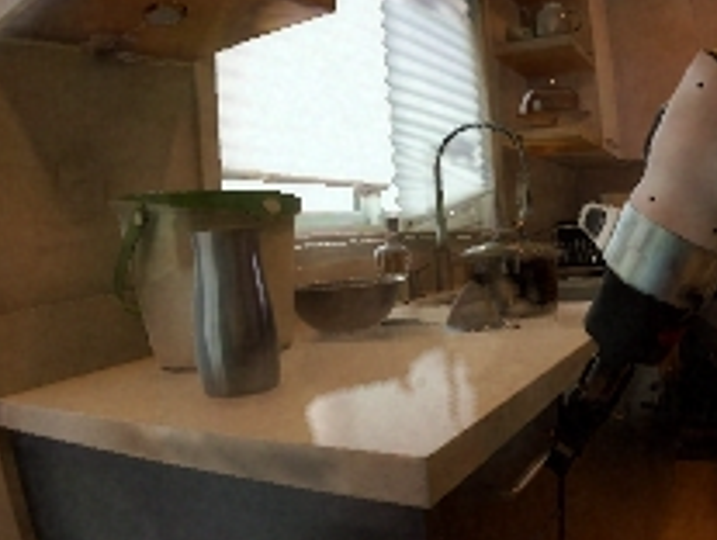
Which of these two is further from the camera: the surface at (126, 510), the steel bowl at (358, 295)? The steel bowl at (358, 295).
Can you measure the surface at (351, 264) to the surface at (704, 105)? 110.2cm.
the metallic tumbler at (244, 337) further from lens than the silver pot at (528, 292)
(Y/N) N.
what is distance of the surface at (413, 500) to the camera 37.7cm.
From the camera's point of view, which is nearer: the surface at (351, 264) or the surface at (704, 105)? The surface at (704, 105).
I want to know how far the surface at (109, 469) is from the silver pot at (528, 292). 66.2cm.
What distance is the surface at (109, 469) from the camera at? 60.5cm.
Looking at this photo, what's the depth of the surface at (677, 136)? 37.1cm.
